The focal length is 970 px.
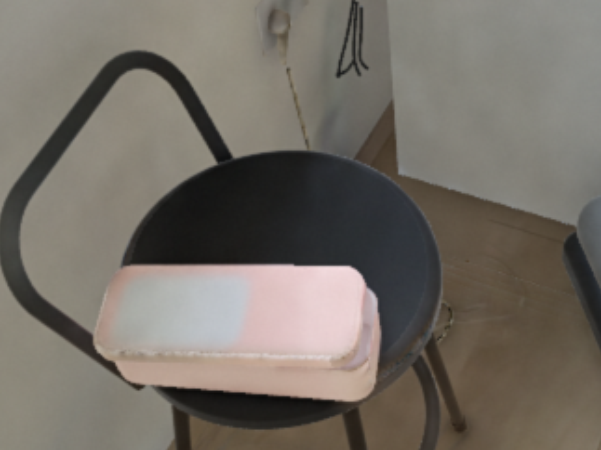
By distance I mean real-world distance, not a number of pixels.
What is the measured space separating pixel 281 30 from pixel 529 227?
21.59 inches

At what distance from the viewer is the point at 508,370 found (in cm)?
132.4

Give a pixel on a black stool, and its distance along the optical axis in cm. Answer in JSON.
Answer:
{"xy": [298, 190], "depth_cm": 90.2}

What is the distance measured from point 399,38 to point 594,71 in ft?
0.91

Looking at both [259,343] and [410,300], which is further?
[410,300]

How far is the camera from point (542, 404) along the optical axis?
4.216ft

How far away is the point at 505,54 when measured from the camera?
1294 mm

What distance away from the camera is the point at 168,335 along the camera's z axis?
28.86 inches

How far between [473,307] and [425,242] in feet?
1.91

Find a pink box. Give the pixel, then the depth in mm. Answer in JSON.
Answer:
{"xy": [300, 331], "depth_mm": 706}

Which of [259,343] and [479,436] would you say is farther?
[479,436]

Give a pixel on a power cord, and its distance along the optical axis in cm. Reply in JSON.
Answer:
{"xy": [280, 21], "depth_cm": 115.3}

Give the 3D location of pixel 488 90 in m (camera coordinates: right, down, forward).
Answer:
(0.264, -0.190, 1.355)

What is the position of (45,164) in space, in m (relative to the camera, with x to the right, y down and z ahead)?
(-0.202, -0.048, 0.773)

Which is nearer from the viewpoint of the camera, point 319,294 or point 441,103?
point 319,294

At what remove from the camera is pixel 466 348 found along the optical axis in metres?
1.36

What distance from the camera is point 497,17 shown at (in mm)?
1255

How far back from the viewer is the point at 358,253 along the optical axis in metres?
0.84

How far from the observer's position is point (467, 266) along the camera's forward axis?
4.752 feet

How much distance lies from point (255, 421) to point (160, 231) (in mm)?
216
